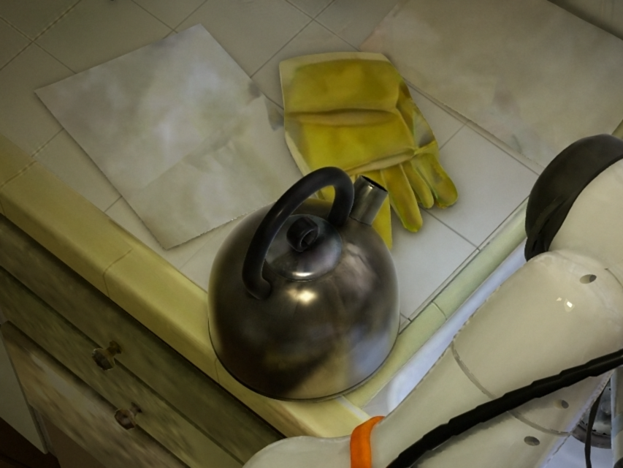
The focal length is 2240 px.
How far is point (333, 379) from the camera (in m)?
2.181
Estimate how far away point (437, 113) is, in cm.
239.4
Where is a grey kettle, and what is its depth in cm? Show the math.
Position in the image: (259, 308)
Endpoints: (208, 288), (398, 281)
Size in the image = sqrt((398 - 208)^2 + (288 - 281)^2) = 190 px
Physical size ≈ 18.6 cm
Distance from the camera = focal length * physical size / size in the image = 2240 * 18.6 / 190 = 219.3 cm
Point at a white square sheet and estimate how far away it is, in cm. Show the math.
Position in the image: (159, 146)
Endpoints: (111, 182), (244, 71)
Size in the image = sqrt((244 - 111)^2 + (182 - 71)^2) = 173 px
Physical size ≈ 19.3 cm
Distance from the camera = focal length * physical size / size in the image = 2240 * 19.3 / 173 = 249.9 cm
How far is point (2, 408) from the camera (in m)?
3.093
